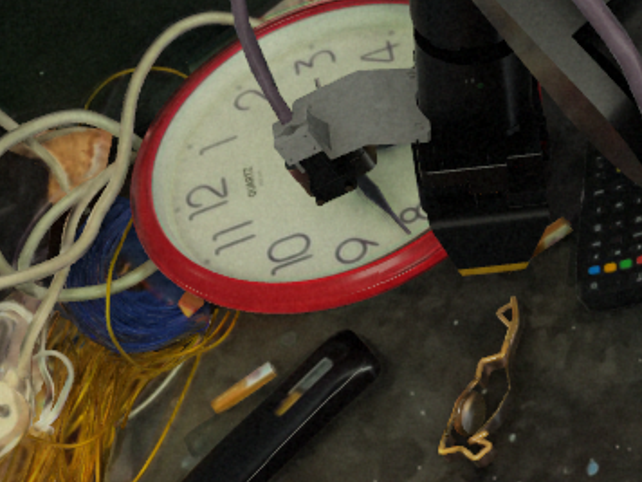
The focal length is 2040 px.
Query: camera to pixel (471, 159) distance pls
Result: About 99 cm from the camera.
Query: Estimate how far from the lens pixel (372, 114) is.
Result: Maybe 101 cm.
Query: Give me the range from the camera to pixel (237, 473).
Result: The camera is 120 cm from pixel (237, 473).
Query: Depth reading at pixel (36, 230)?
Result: That's 134 cm.
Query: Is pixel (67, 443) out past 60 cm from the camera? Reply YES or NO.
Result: YES
